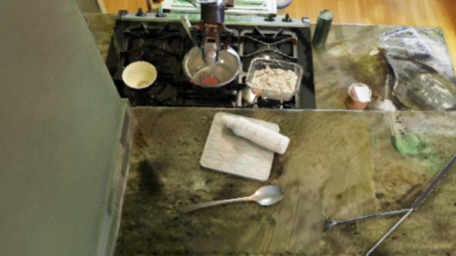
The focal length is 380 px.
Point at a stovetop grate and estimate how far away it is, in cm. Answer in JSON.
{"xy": [121, 64], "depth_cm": 143.0}
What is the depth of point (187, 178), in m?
1.081
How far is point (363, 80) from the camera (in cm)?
148.1
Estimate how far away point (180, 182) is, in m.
1.076
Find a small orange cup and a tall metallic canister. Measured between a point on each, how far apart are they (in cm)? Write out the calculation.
Small orange cup: at (361, 93), depth ≈ 133.2 cm
Tall metallic canister: at (323, 32), depth ≈ 145.5 cm
Gap in the image plane ≈ 28.0 cm
Depth gap = 145.5 - 133.2 = 12.3 cm
Distance = sqrt(gap in the image plane^2 + depth gap^2) = sqrt(28.0^2 + 12.3^2) = 30.6 cm
